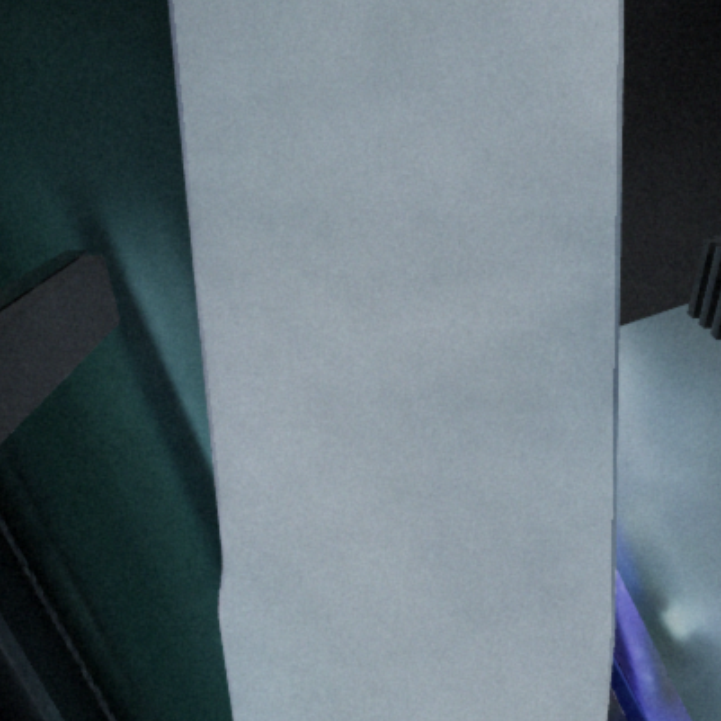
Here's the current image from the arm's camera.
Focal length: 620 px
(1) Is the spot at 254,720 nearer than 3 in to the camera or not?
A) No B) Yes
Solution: A
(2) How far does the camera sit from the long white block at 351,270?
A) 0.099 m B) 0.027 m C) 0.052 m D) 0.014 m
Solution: A
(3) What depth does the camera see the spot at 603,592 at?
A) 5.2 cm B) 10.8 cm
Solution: B
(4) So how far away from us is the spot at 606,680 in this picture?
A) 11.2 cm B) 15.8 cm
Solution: A
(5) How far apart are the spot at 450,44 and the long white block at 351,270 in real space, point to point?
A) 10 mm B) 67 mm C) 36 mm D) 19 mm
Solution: C
